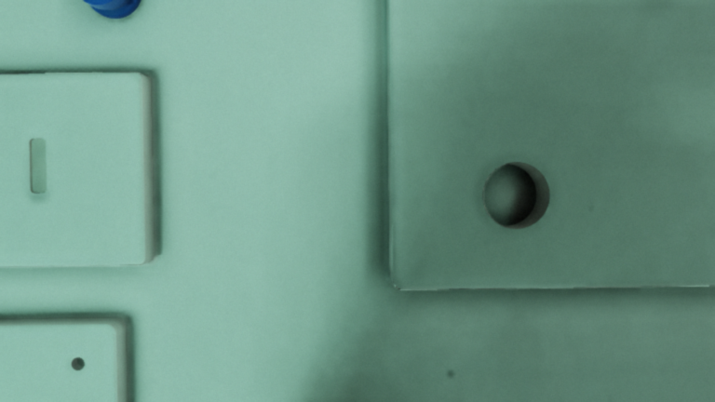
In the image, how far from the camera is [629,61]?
191 millimetres

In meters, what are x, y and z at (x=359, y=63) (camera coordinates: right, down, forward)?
(0.001, -0.037, 0.204)

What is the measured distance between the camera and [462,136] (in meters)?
0.19

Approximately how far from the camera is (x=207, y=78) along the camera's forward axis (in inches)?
8.03

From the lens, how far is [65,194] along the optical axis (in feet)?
0.64

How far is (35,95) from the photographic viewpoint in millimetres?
195

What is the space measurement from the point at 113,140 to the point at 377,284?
7.9 cm

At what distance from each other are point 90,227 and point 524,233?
11.2 cm

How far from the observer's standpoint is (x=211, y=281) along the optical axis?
20.5 centimetres

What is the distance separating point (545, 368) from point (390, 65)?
0.09 meters

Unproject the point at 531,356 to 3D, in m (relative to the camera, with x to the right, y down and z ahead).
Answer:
(0.047, 0.043, 0.206)

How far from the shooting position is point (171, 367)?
0.20m

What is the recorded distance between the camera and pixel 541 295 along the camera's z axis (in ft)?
0.67

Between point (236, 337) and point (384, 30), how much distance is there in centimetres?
9.2

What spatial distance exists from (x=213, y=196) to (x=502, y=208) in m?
0.08

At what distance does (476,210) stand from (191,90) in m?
0.08

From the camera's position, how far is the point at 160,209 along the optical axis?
8.05 inches

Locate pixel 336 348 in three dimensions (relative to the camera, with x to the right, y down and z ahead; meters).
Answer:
(-0.006, 0.040, 0.205)
